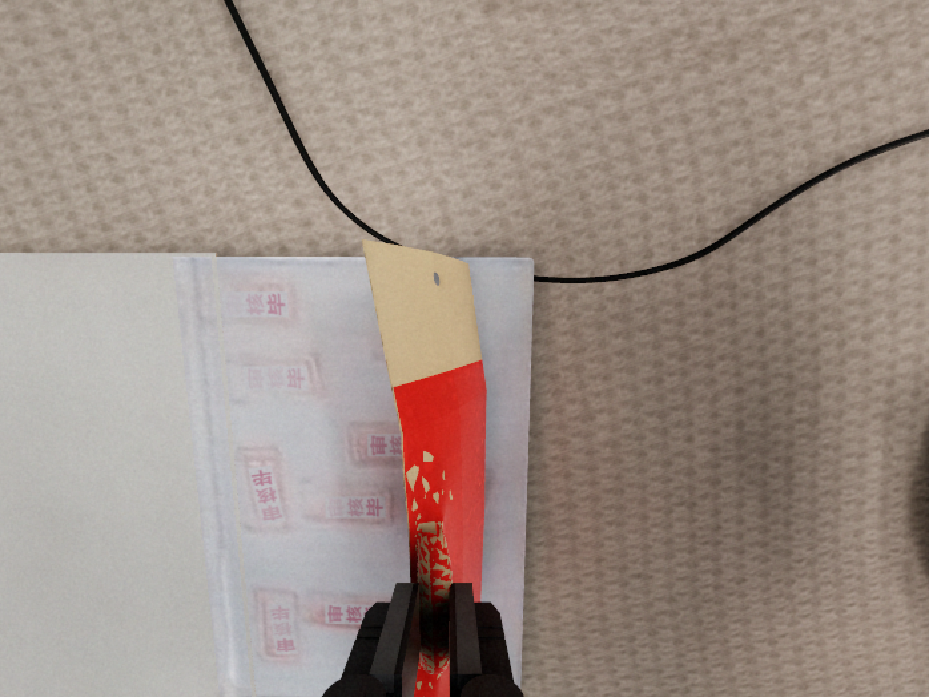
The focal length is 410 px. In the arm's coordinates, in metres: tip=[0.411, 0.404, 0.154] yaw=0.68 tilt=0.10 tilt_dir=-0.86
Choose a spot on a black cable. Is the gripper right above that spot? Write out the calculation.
Black cable: pixel (753, 218)
Going straight down, the gripper lands at: (441, 505)
Error right in the picture ≈ 0.132 m
Error up in the picture ≈ 0.126 m
Picture right, in the arm's axes = (cos(yaw), sin(yaw)) = (cos(0.68), sin(0.68)) = (0.778, 0.629)
Picture up, in the arm's axes = (-sin(yaw), cos(yaw)) = (-0.629, 0.778)
Move = error right · picture right + error up · picture up = 0.132 · (0.778, 0.629) + 0.126 · (-0.629, 0.778) = (0.023, 0.181) m
New position = tip + move = (0.411, 0.404) + (0.023, 0.181) = (0.434, 0.585) m
Length of the move = √(0.023² + 0.181²) = 0.182 m
Lined up (within 0.02 m)? 0.182 ≥ 0.02, so no
